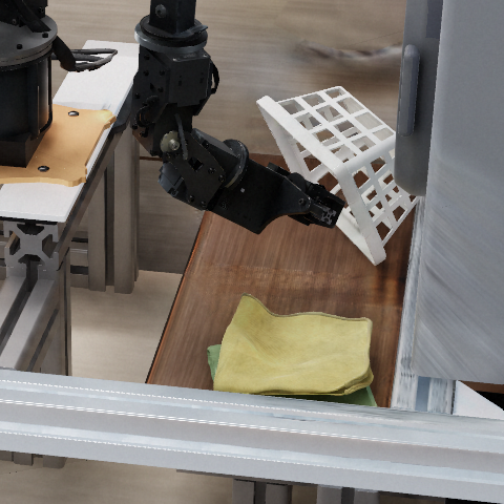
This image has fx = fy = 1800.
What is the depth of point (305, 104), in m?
1.45
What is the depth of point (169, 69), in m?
1.19
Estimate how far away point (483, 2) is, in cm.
106.2
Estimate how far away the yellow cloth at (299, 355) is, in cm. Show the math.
Physical span ≈ 10.5 cm
Endpoints: (222, 340), (371, 370)
Span in pixels = √((371 − 222)² + (370 − 340)²) = 152 px
Depth = focal length × physical span ÷ span in pixels = 1800 × 10.5 ÷ 152 = 124.3 cm
